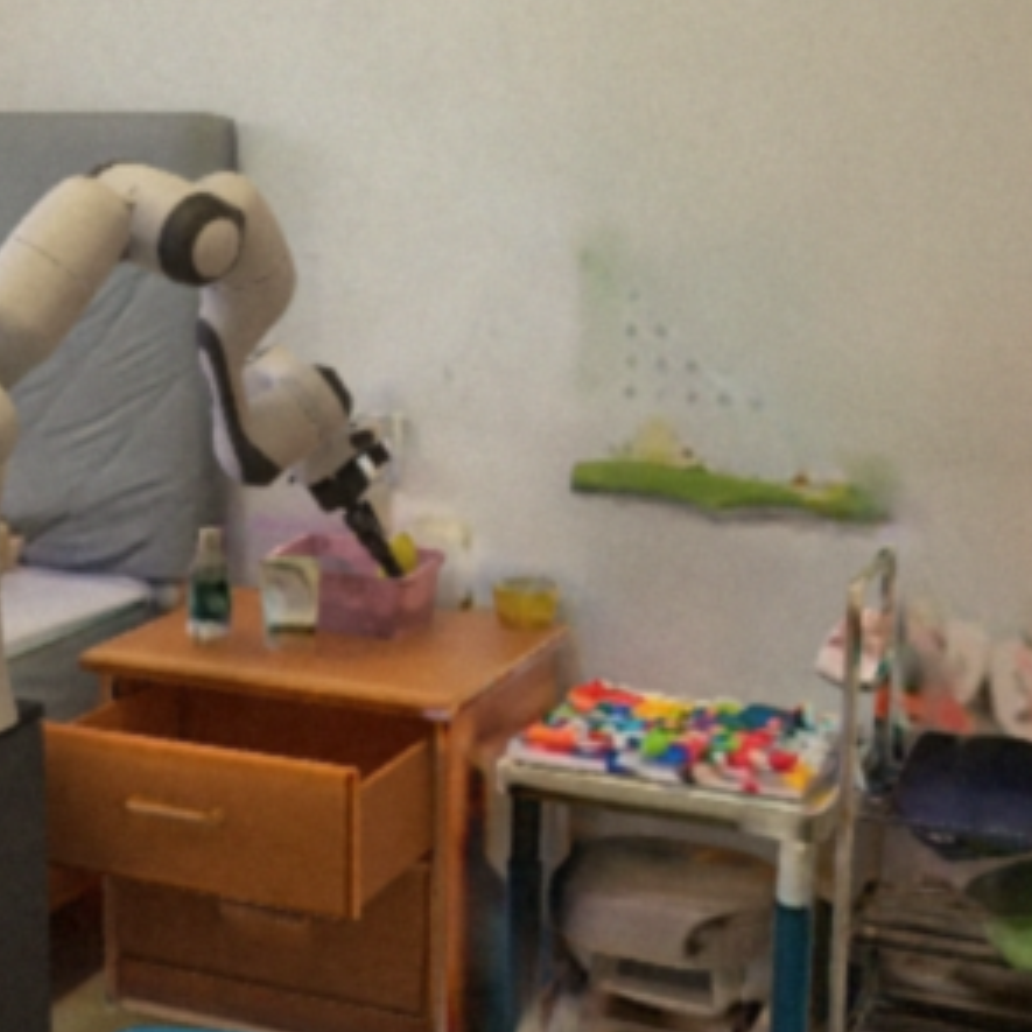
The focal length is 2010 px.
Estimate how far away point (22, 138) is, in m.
2.882
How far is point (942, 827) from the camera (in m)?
2.310
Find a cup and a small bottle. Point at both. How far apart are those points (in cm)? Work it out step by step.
Cup: at (288, 610), depth ≈ 255.2 cm
Small bottle: at (215, 627), depth ≈ 257.3 cm
Gap in the image plane ≈ 9.8 cm
Depth gap = 257.3 - 255.2 = 2.1 cm
Distance = √(gap in the image plane² + depth gap²) = √(9.8² + 2.1²) = 10.0 cm
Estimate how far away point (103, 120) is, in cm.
283.3
